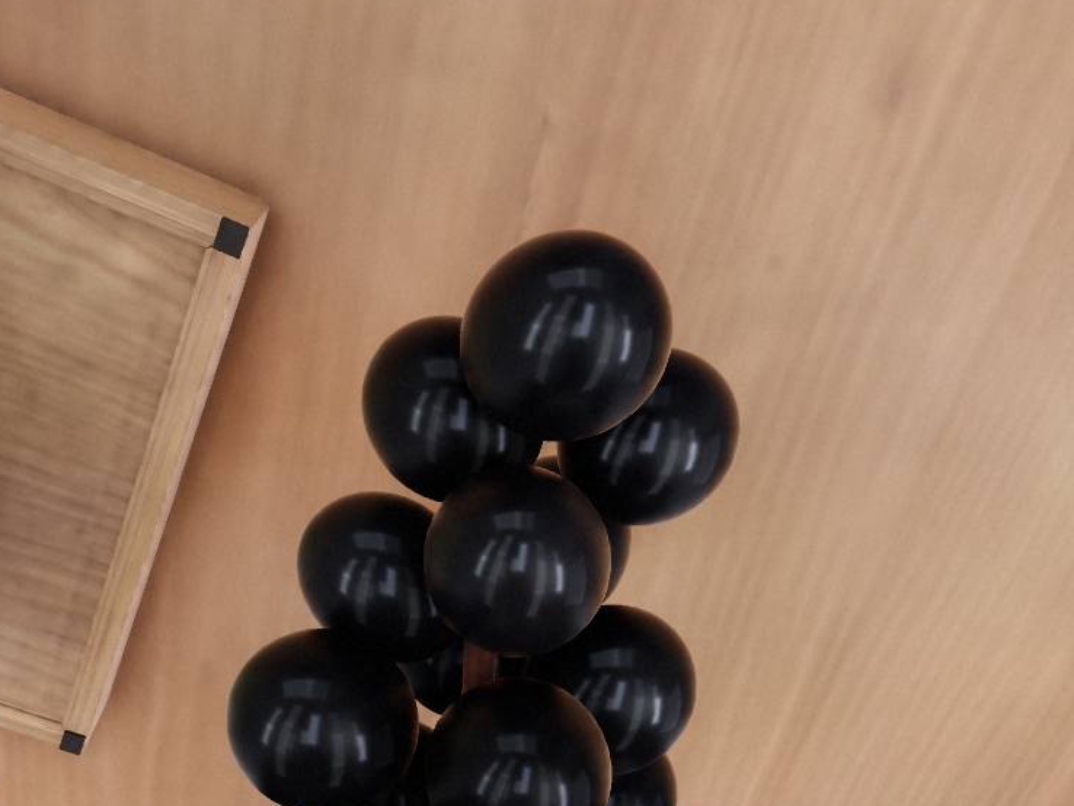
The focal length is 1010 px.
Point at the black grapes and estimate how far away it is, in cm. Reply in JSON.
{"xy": [521, 739], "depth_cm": 10.1}
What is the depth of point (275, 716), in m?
0.11
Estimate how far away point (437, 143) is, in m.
0.22
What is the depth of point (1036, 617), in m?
0.28
